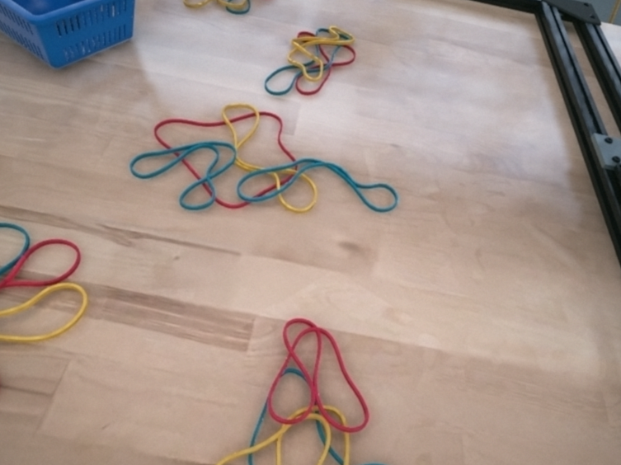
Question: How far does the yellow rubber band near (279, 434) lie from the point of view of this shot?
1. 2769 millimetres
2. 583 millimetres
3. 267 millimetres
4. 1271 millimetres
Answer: 3

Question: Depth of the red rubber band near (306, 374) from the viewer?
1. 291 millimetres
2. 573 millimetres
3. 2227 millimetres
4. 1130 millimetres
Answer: 1

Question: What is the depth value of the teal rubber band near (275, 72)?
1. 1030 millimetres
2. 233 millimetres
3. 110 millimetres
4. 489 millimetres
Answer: 4

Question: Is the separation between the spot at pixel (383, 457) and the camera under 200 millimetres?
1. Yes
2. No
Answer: 2

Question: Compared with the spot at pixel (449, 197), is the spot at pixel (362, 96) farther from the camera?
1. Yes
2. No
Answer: 1

